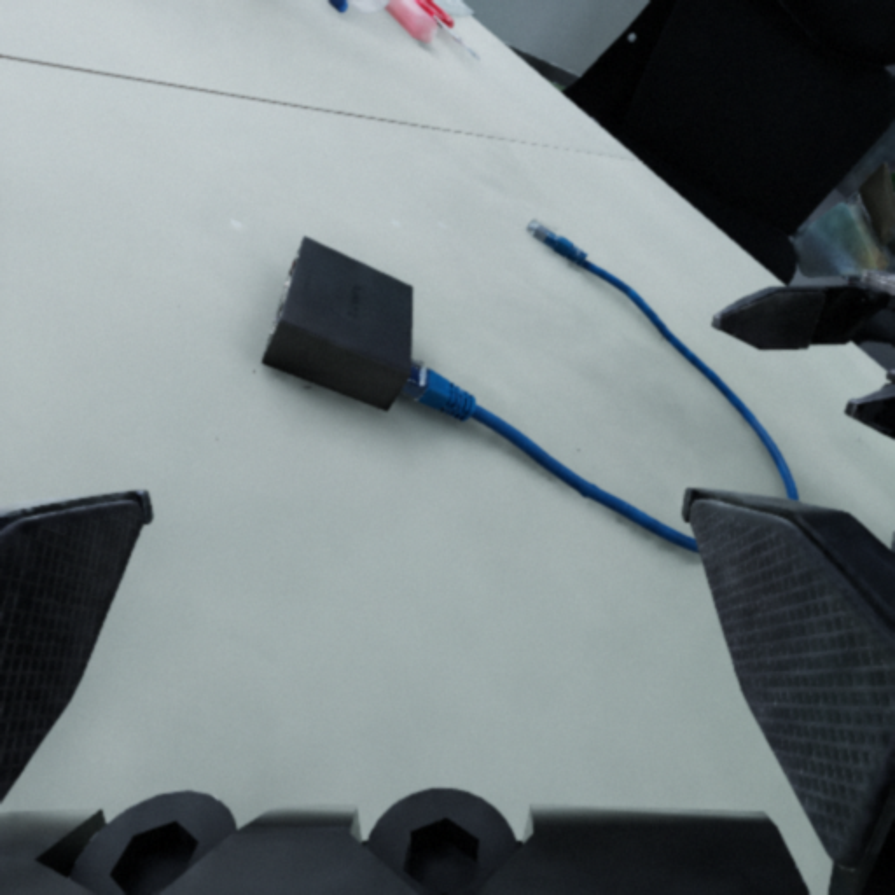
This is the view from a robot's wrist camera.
Is the spot at [654, 577] positioned to the left or right of the gripper in this frame?
right
In the direction the gripper is pointing, how far off is the blue ethernet cable plug @ [429, 390] in inches? Number only.
4.7
Which way should you move, and how far in each direction, so you point directly at the blue ethernet cable @ [658, 530] in inches? Number only. Use signs: + is right and up.
[3.4, -3.2]
Where does the small black box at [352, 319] sit, left or right, with respect to the gripper?
left
The small black box: how far in front of the fingers, along the direction the hand points in inches? Number only.
4.7
Relative to my gripper, is the spot at [187, 659] on the left or the right?
left
What is the forward (approach-axis) distance from the jaw tips to the blue ethernet cable @ [658, 530] in inches? Number only.
4.8
